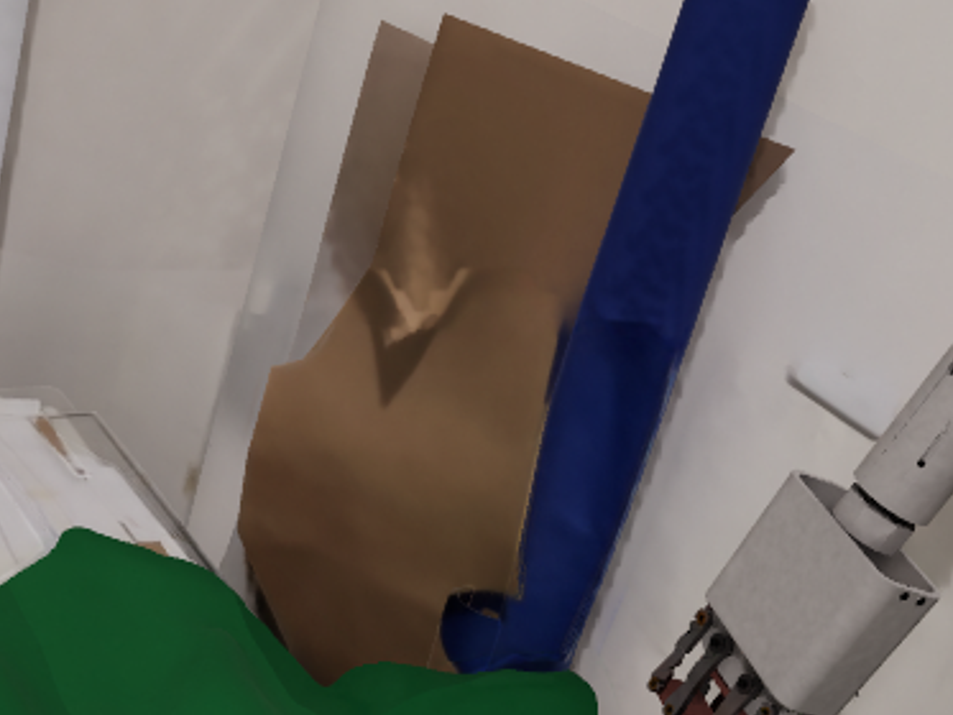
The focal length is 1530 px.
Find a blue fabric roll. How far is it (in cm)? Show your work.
Pixel: (673, 180)
Edge pixels: (587, 285), (694, 326)
Size in pixels = √((694 - 587)² + (326 - 285)²) = 115 px
Physical size ≈ 7.1 cm
Depth = focal length · physical size / size in pixels = 1530 · 7.1 / 115 = 94.5 cm
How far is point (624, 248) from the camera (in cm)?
95.0
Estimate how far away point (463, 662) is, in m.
1.09
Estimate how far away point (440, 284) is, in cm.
109.5
